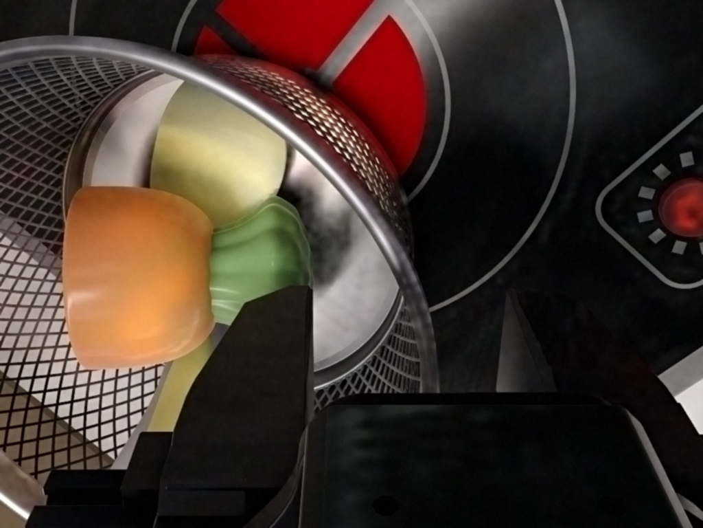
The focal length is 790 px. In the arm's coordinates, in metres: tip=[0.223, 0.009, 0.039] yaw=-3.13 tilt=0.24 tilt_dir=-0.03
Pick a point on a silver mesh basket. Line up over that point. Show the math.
Silver mesh basket: pixel (378, 269)
Spot straight below the gripper: (439, 248)
Error right in the picture ≈ -0.013 m
Error up in the picture ≈ -0.006 m
Picture right, in the arm's axes = (cos(yaw), sin(yaw)) = (cos(-3.13), sin(-3.13)) = (-1.000, -0.012)
Picture up, in the arm's axes = (-sin(yaw), cos(yaw)) = (0.012, -1.000)
Move = error right × picture right + error up × picture up = -0.013 × (-1.000, -0.012) + (-0.006) × (0.012, -1.000) = (0.013, 0.006) m
Goal = tip + move = (0.223, 0.009) + (0.013, 0.006) = (0.236, 0.015) m
Distance to move = √(0.013² + 0.006²) = 0.014 m
Lined up before the move (within 0.02 m)? 0.014 < 0.02, so yes
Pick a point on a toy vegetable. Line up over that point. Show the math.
Toy vegetable: pixel (114, 245)
Spot straight below the gripper: (439, 248)
Error right in the picture ≈ -0.055 m
Error up in the picture ≈ 0.013 m
Picture right, in the arm's axes = (cos(yaw), sin(yaw)) = (cos(-3.13), sin(-3.13)) = (-1.000, -0.012)
Picture up, in the arm's axes = (-sin(yaw), cos(yaw)) = (0.012, -1.000)
Move = error right × picture right + error up × picture up = -0.055 × (-1.000, -0.012) + 0.013 × (0.012, -1.000) = (0.055, -0.012) m
Goal = tip + move = (0.223, 0.009) + (0.055, -0.012) = (0.278, -0.003) m
Distance to move = √(0.055² + (-0.012)²) = 0.056 m
Lined up before the move (within 0.02 m)? 0.056 ≥ 0.02, so no
